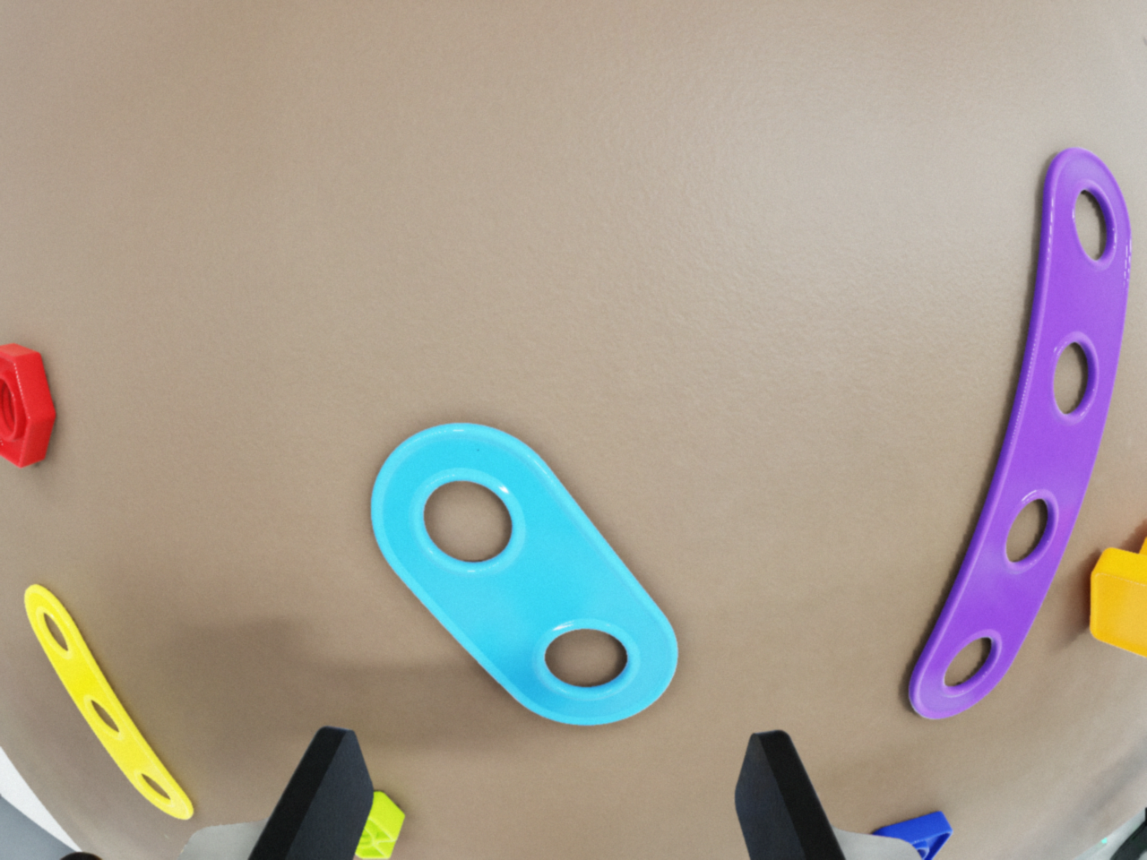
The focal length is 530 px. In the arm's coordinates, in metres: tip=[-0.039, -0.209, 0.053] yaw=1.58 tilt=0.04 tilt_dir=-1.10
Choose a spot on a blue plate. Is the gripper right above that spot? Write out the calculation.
Blue plate: pixel (545, 595)
Where the gripper would land: (564, 616)
Gap right in the image ≈ -0.005 m
Gap up in the image ≈ 0.006 m
Image right, in the arm's axes = (cos(yaw), sin(yaw)) = (cos(1.58), sin(1.58)) = (-0.009, 1.000)
Image up, in the arm's axes = (-sin(yaw), cos(yaw)) = (-1.000, -0.009)
Move = gap right × image right + gap up × image up = -0.005 × (-0.009, 1.000) + 0.006 × (-1.000, -0.009) = (-0.006, -0.005) m
New position = tip + move = (-0.039, -0.209) + (-0.006, -0.005) = (-0.045, -0.214) m
Distance to move = √((-0.006)² + (-0.005)²) = 0.008 m
Lined up (within 0.02 m)? 0.008 < 0.02, so yes
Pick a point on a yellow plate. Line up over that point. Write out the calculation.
Yellow plate: pixel (80, 666)
Where the gripper would land: (564, 616)
Gap right in the image ≈ -0.240 m
Gap up in the image ≈ -0.072 m
Image right, in the arm's axes = (cos(yaw), sin(yaw)) = (cos(1.58), sin(1.58)) = (-0.009, 1.000)
Image up, in the arm's axes = (-sin(yaw), cos(yaw)) = (-1.000, -0.009)
Move = gap right × image right + gap up × image up = -0.240 × (-0.009, 1.000) + (-0.072) × (-1.000, -0.009) = (0.074, -0.239) m
New position = tip + move = (-0.039, -0.209) + (0.074, -0.239) = (0.035, -0.448) m
Distance to move = √(0.074² + (-0.239)²) = 0.250 m
Lined up already (within 0.02 m)? 0.250 ≥ 0.02, so no
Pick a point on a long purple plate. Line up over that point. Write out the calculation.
Long purple plate: pixel (1060, 477)
Where the gripper would land: (564, 616)
Gap right in the image ≈ 0.162 m
Gap up in the image ≈ 0.037 m
Image right, in the arm's axes = (cos(yaw), sin(yaw)) = (cos(1.58), sin(1.58)) = (-0.009, 1.000)
Image up, in the arm's axes = (-sin(yaw), cos(yaw)) = (-1.000, -0.009)
Move = gap right × image right + gap up × image up = 0.162 × (-0.009, 1.000) + 0.037 × (-1.000, -0.009) = (-0.038, 0.162) m
New position = tip + move = (-0.039, -0.209) + (-0.038, 0.162) = (-0.077, -0.047) m
Distance to move = √((-0.038)² + 0.162²) = 0.166 m
Lined up already (within 0.02 m)? 0.166 ≥ 0.02, so no
